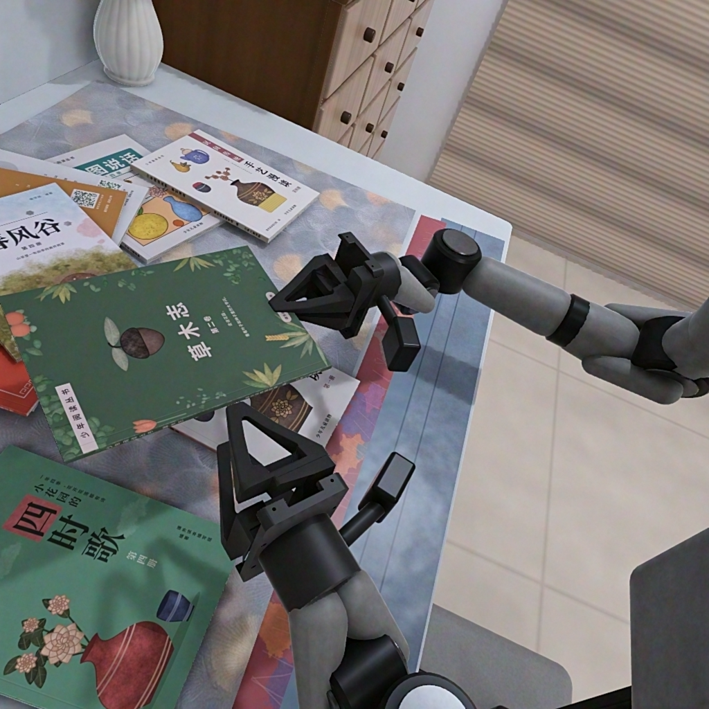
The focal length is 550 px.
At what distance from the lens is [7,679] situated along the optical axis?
0.395 m

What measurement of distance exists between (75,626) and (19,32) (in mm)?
821

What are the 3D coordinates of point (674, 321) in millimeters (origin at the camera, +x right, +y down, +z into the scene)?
(357, -37, 619)

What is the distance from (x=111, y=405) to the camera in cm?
42.3

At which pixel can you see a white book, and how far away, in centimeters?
[195,159], 84.9 centimeters

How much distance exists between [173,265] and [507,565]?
3.985ft

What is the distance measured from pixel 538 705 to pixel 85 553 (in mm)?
928

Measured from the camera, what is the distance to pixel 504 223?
102.2 cm

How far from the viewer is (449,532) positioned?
142.3 cm

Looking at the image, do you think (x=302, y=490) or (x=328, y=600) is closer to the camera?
(x=328, y=600)

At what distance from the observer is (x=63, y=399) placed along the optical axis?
41.6 centimetres

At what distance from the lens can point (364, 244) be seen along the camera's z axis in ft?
2.808

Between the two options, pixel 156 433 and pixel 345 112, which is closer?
pixel 156 433

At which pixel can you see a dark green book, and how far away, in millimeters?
(106,347), 455 millimeters

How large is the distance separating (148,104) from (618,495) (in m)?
1.597

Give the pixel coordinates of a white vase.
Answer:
(121,30)

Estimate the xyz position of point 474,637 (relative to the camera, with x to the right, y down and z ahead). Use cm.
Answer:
(23.1, 54.5, 106.9)

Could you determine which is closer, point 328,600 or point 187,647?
point 328,600

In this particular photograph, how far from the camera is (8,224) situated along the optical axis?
645 millimetres

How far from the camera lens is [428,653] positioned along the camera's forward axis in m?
1.025
